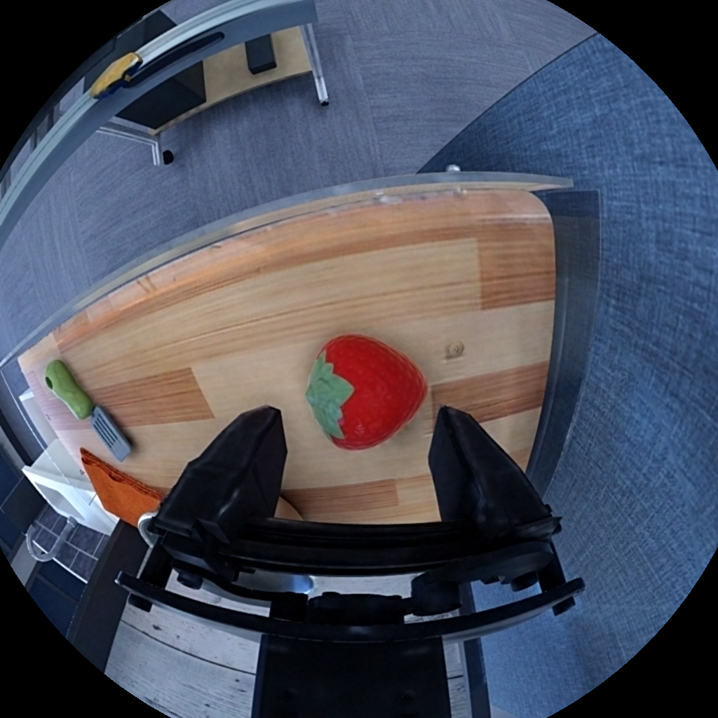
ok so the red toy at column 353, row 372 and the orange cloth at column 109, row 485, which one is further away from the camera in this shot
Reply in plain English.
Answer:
That's the orange cloth.
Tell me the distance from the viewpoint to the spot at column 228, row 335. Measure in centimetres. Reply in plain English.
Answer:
Maybe 11.1cm.
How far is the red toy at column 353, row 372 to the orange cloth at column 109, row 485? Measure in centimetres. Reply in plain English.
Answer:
I get 26.1cm.
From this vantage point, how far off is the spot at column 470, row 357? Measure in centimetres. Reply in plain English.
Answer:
Around 11.8cm.
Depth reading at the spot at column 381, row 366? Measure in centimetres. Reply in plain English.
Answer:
That's 8.3cm.
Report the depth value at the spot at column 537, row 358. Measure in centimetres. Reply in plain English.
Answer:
Somewhere near 11.8cm.
